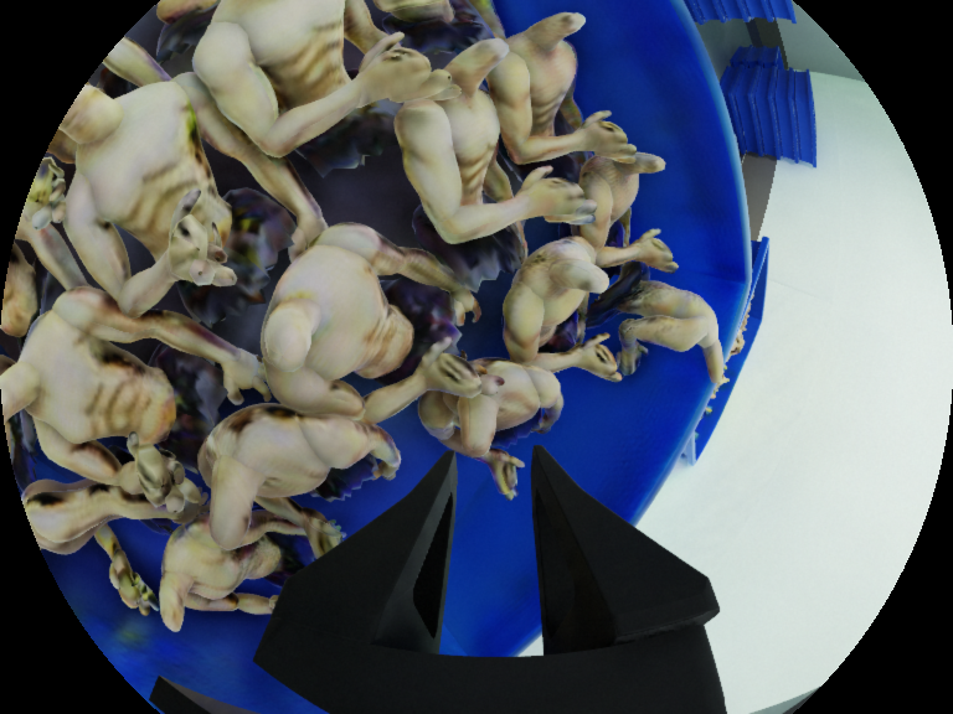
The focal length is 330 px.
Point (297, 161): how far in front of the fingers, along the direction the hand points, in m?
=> 0.064 meters
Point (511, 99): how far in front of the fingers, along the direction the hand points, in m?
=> 0.073 meters
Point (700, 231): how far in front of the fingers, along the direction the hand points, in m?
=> 0.147 meters
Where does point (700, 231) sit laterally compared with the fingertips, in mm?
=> right: 161 millimeters
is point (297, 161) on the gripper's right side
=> no
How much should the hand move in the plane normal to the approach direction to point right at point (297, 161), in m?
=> left: 0.096 meters / up: 0.113 meters
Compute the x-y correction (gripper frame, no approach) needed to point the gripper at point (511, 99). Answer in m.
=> right: 0.007 meters / up: 0.135 meters
